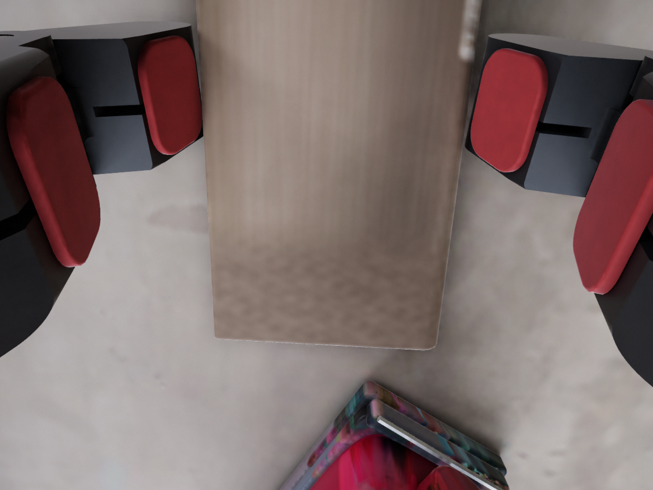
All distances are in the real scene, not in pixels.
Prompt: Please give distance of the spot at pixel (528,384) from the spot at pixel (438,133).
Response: 5.8 inches

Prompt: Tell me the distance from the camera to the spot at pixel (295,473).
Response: 9.1 inches

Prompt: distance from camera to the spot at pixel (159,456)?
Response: 9.4 inches

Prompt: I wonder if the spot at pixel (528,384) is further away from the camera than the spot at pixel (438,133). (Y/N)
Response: Y

